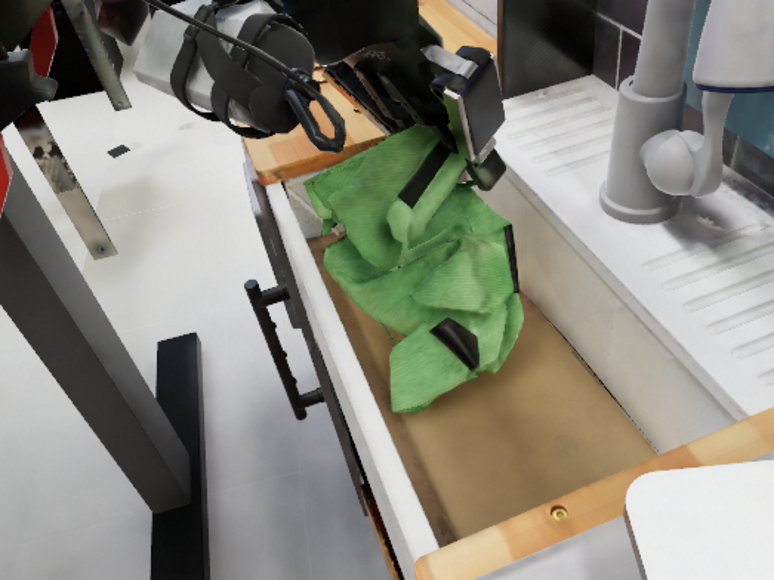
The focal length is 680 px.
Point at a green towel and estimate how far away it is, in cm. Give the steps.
Location: (412, 221)
Edge pixels: (371, 147), (478, 372)
Apparent size = √((478 - 371)² + (372 - 147)²) = 249 px
Actual size ≈ 15.2 cm
Distance from the camera = focal length × actual size / apparent size = 680 × 15.2 / 249 = 41.5 cm
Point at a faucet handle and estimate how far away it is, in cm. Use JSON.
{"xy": [702, 154], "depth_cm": 34.0}
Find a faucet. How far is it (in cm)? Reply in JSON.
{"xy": [768, 31], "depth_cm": 23.9}
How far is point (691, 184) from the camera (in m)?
0.35
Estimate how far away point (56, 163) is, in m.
0.48
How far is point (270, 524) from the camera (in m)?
0.93
